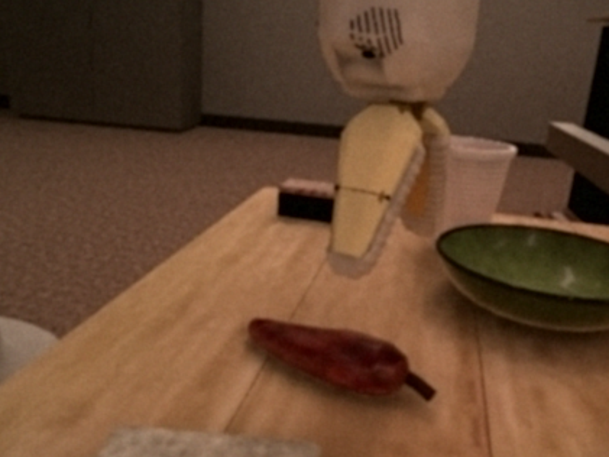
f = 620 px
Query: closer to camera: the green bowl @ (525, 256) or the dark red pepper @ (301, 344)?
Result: The dark red pepper.
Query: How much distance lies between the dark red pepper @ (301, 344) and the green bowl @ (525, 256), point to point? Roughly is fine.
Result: 33 centimeters.
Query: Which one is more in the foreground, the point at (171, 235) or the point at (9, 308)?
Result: The point at (9, 308).
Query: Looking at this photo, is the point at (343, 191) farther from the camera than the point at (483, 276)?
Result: No.
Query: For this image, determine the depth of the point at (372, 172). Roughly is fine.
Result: 35 centimeters.
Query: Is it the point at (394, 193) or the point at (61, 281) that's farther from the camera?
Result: The point at (61, 281).
